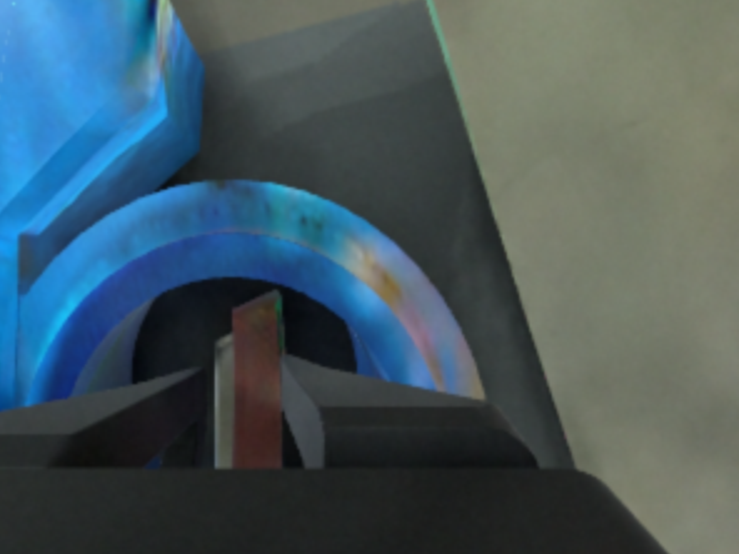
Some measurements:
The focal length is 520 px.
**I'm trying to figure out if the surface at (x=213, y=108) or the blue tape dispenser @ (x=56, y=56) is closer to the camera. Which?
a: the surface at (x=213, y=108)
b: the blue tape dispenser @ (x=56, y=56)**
b

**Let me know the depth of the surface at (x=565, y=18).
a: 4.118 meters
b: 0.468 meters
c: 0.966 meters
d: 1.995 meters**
c

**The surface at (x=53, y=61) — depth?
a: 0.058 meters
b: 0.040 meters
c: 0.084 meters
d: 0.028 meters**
c

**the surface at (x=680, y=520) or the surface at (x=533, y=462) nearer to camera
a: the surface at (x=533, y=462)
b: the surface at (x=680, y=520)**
a

